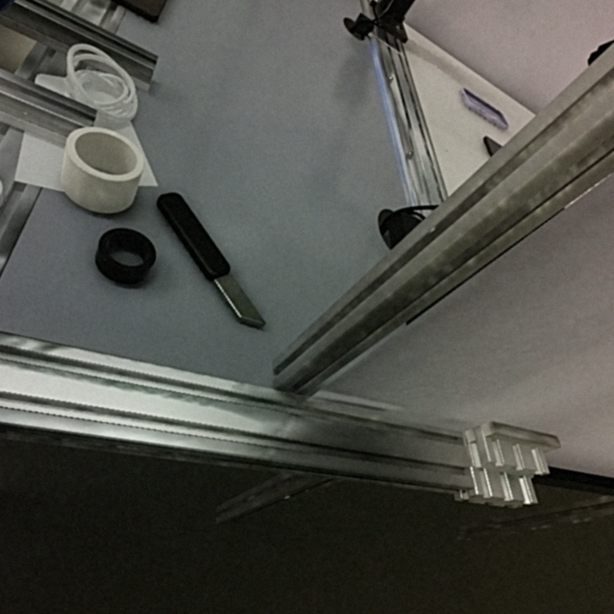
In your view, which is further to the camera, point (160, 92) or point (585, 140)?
point (160, 92)

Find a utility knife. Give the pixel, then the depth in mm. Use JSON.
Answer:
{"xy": [228, 285], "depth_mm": 393}

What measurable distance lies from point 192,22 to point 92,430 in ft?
1.927

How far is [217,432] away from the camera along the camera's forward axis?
0.330 m

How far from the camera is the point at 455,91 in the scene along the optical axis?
1.112m

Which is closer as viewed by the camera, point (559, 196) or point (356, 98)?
point (559, 196)

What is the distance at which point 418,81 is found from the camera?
3.295 ft

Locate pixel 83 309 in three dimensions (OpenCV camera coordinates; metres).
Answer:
(-0.166, 0.002, 0.321)

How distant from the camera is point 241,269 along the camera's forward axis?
423 mm

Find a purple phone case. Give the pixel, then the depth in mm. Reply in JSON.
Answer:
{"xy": [495, 116], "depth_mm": 1158}

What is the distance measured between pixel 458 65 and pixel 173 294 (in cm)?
123.5

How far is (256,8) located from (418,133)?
0.354 m

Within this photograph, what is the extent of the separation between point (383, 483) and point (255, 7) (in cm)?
77.3

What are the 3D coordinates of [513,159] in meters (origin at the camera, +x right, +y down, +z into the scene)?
(0.096, -0.069, 0.207)

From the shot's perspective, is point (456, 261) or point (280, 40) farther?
point (280, 40)

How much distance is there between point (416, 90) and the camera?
0.969 meters

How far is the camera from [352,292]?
29.7cm

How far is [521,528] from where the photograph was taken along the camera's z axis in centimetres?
119.1

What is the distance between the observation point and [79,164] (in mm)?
337
